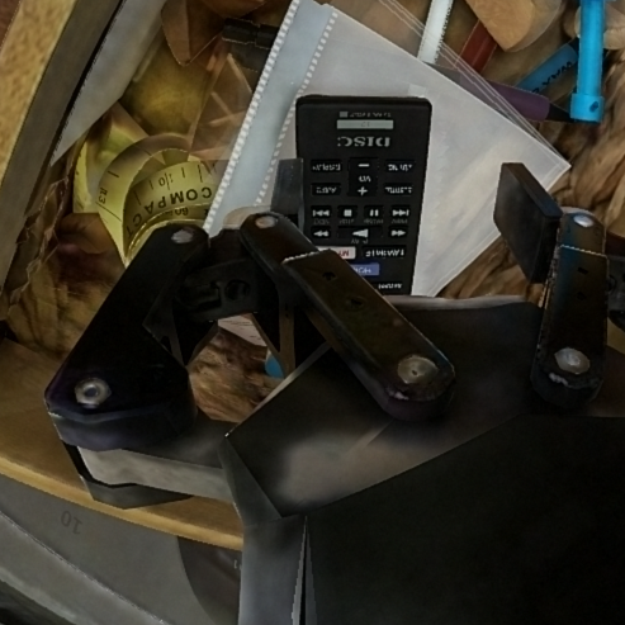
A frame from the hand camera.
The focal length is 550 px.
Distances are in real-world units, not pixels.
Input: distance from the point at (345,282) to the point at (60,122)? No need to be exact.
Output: 10 centimetres.
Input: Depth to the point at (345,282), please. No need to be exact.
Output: 10 centimetres.
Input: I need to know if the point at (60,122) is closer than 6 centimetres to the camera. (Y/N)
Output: N.
